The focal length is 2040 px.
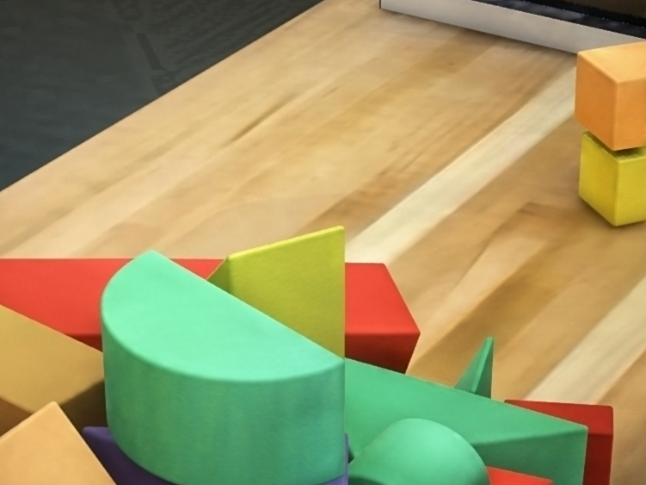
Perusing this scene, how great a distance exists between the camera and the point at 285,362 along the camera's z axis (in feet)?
1.68

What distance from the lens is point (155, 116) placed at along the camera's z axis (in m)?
1.09

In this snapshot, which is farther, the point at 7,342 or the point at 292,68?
the point at 292,68

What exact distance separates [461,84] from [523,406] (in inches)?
18.12

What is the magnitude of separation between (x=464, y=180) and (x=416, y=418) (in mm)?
407

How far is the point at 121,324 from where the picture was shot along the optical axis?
52.9 centimetres

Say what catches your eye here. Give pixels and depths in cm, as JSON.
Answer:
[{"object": "green block", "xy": [203, 351], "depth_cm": 51.7}, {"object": "orange block", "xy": [625, 109], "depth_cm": 95.0}]

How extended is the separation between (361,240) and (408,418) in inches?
13.50

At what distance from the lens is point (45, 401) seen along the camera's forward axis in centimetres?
56.1

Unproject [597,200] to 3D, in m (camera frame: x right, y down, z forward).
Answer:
(0.132, -0.020, 0.987)

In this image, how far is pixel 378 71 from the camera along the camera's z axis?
1145 mm

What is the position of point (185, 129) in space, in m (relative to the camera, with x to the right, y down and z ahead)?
(-0.073, -0.059, 1.076)

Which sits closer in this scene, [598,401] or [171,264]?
[171,264]

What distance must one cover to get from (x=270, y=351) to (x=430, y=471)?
8.2 cm

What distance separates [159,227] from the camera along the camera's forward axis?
3.206 ft

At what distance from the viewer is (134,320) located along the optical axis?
53.1 cm

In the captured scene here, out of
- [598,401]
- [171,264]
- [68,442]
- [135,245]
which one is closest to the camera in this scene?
[68,442]

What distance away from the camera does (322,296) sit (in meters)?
0.58
